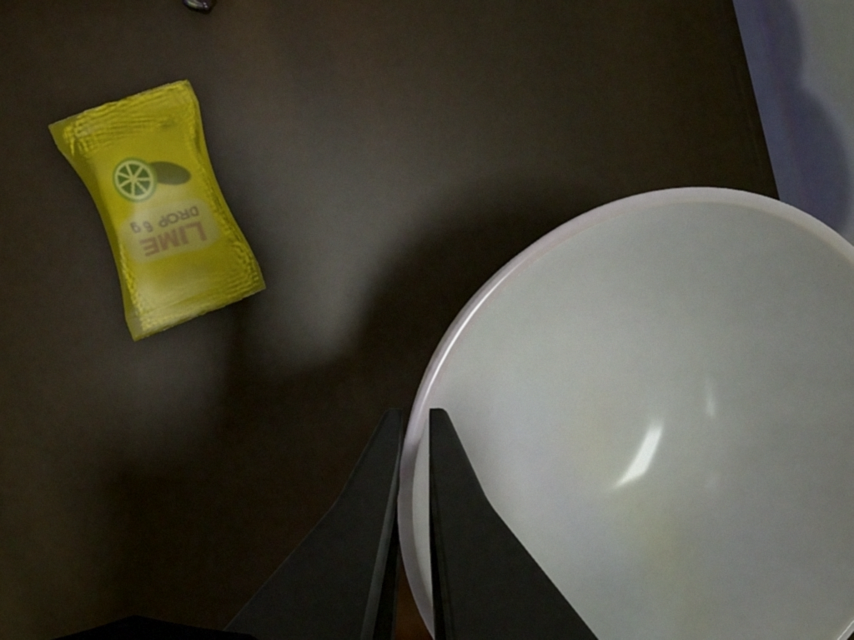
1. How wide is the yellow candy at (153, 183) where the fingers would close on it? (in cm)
Roughly 3.1 centimeters
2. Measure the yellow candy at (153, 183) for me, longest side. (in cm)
Roughly 6.0 centimeters
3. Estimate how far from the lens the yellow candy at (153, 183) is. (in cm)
Roughly 16.8 centimeters
